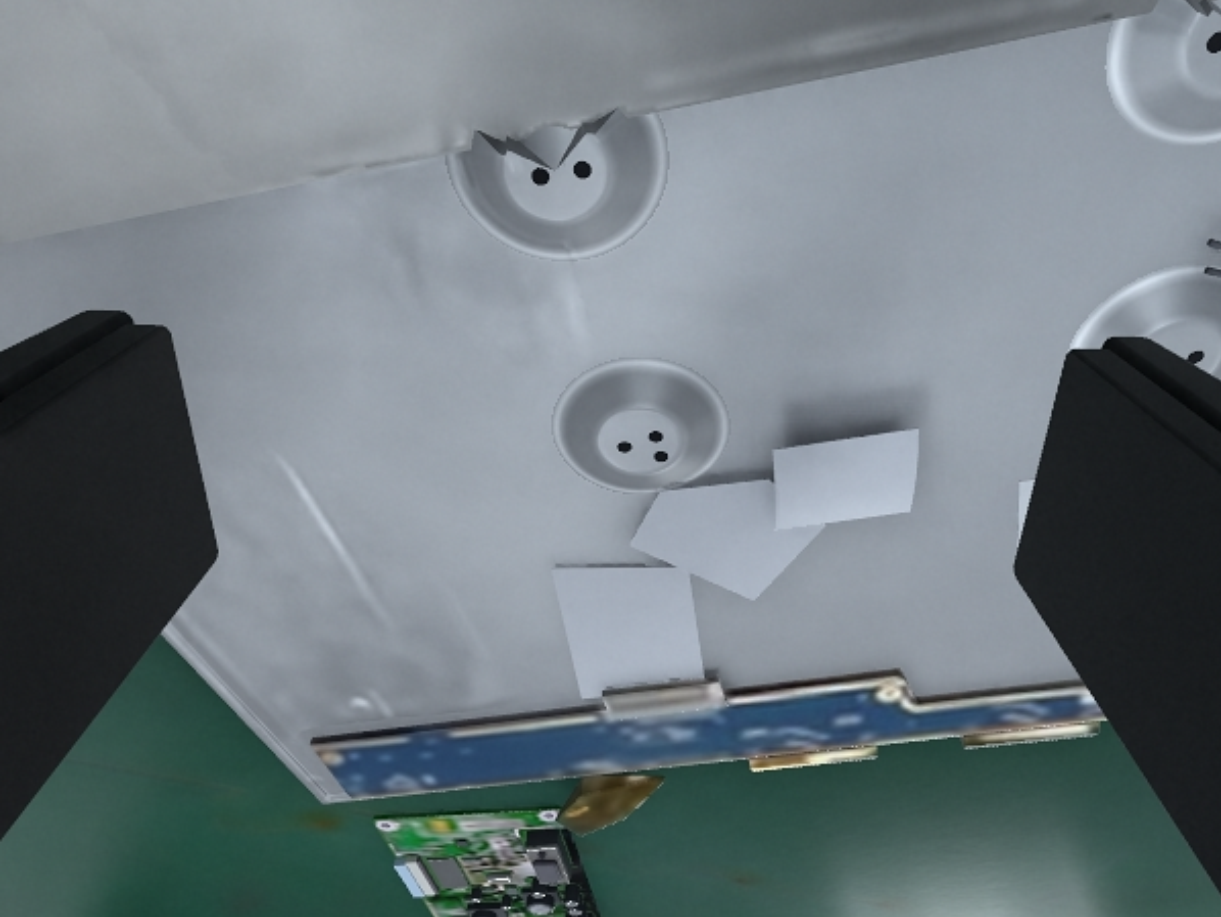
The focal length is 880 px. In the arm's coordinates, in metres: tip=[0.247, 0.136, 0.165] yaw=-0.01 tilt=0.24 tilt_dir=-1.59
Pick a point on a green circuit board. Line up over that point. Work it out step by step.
Green circuit board: at (509, 860)
Spot straight below the gripper: (636, 82)
Gap right in the image ≈ -0.046 m
Gap up in the image ≈ -0.310 m
Image right, in the arm's axes = (cos(yaw), sin(yaw)) = (cos(-0.01), sin(-0.01)) = (1.000, -0.010)
Image up, in the arm's axes = (-sin(yaw), cos(yaw)) = (0.010, 1.000)
Move = gap right × image right + gap up × image up = -0.046 × (1.000, -0.010) + (-0.310) × (0.010, 1.000) = (-0.049, -0.310) m
Target = tip + move = (0.247, 0.136) + (-0.049, -0.310) = (0.198, -0.174) m
Length of the move = √((-0.049)² + (-0.310)²) = 0.314 m
Lined up before moving (within 0.02 m)? 0.314 ≥ 0.02, so no
